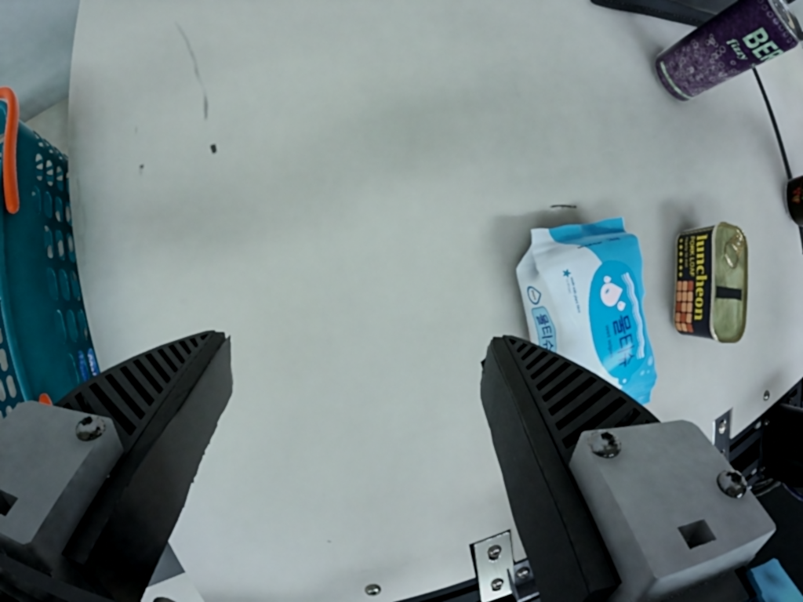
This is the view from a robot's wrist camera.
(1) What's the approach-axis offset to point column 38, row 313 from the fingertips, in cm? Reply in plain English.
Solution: The forward offset of point column 38, row 313 from the gripper's fingertips along the gripper's axis is 7.1 centimetres.
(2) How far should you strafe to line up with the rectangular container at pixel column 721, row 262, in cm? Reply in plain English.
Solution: To be in line with the rectangular container at pixel column 721, row 262, the fingertips should slide 27.6 centimetres right.
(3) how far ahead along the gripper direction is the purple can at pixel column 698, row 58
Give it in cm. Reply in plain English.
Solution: Measured along the approach axis, the fingertips are short of the purple can at pixel column 698, row 58 by 18.5 centimetres.
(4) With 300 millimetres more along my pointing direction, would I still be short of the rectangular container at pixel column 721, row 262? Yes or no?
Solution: No
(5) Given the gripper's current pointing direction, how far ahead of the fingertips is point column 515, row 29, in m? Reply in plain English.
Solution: To be level with point column 515, row 29, the gripper must still advance 0.227 metres.
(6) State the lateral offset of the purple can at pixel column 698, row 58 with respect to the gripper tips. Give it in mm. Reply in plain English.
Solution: Lining my fingers up with the purple can at pixel column 698, row 58 takes a sideways move of 276 millimetres right.
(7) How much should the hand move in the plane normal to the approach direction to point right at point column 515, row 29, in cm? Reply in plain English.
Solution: To center point column 515, row 29 on the tool axis, the gripper moves 11.3 centimetres right and 17.3 centimetres up.
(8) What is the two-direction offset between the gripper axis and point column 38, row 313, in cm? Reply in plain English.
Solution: The sideways and vertical offset from the gripper's axis to point column 38, row 313 is 23.7 centimetres left and 1.6 centimetres down.
